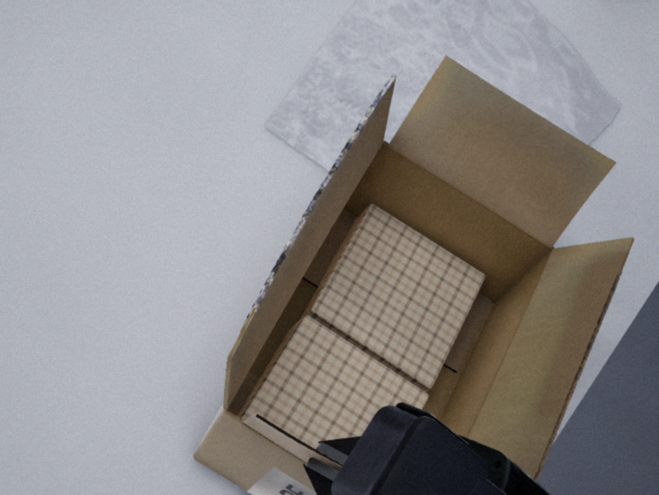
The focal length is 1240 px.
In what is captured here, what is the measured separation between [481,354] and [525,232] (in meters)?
0.09

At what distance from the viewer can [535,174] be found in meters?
0.82

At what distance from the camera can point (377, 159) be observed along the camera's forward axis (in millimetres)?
844

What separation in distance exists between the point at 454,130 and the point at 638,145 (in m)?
0.27

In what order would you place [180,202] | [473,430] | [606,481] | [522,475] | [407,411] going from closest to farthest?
[407,411]
[522,475]
[473,430]
[180,202]
[606,481]

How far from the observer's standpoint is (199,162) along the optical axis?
89.6cm

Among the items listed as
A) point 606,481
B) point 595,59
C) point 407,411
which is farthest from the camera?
point 606,481

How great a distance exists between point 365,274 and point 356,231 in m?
0.03

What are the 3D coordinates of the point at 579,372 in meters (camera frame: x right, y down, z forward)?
(0.148, 0.074, 0.732)

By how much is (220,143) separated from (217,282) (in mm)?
109

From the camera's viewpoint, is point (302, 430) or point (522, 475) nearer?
point (522, 475)

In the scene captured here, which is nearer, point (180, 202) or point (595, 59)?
point (180, 202)

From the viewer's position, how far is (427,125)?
32.38 inches

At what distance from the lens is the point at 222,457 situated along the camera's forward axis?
777 mm

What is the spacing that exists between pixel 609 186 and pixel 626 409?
3.071 ft

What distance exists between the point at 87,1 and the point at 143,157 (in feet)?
0.44

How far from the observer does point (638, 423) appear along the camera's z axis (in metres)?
1.86

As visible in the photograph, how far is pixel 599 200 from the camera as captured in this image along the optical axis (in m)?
0.99

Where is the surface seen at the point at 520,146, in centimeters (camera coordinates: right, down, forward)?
(12.5, -6.6, 81.5)

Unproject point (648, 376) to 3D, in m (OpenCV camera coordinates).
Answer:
(0.488, 0.198, 1.899)

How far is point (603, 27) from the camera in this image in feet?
3.51

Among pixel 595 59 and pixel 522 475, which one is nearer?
pixel 522 475

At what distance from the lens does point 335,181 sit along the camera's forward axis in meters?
0.74
